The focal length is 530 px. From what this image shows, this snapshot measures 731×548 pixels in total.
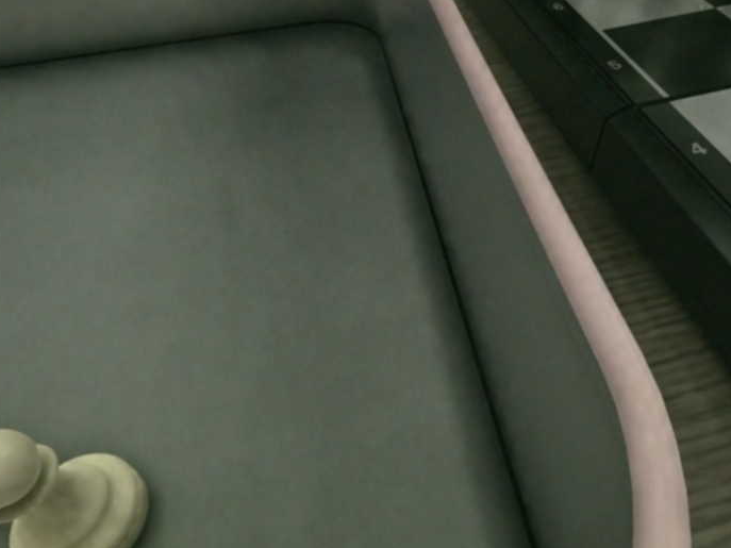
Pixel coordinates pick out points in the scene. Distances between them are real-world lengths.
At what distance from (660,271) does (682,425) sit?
3.2cm

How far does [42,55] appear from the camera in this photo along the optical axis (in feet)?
0.570

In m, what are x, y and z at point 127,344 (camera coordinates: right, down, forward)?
(-0.041, 0.012, 0.100)

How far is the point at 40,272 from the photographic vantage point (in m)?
0.114

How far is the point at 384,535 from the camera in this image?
0.072 m

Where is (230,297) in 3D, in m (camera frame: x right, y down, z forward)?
(-0.025, 0.004, 0.103)

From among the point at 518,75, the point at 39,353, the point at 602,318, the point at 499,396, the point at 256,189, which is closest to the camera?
the point at 602,318

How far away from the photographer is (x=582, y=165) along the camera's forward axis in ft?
0.397

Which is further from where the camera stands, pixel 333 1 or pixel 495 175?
pixel 333 1

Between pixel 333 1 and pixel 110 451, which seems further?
pixel 333 1

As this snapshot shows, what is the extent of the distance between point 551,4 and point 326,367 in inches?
4.53

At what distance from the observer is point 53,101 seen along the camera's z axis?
158mm

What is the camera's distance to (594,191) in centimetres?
11.5

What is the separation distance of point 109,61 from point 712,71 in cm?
16.7

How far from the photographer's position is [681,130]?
0.098m

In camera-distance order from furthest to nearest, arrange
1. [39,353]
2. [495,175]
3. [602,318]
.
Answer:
[39,353] > [495,175] > [602,318]

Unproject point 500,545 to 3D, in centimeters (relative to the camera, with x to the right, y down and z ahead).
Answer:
(1.8, 3.6, 6.9)

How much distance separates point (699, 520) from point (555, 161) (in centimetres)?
8.1

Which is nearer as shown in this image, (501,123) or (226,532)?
(501,123)

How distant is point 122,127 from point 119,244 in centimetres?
4.5

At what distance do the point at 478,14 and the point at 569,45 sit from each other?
0.057 meters

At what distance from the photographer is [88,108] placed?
15.4cm

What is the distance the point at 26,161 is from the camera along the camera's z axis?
14.1 cm
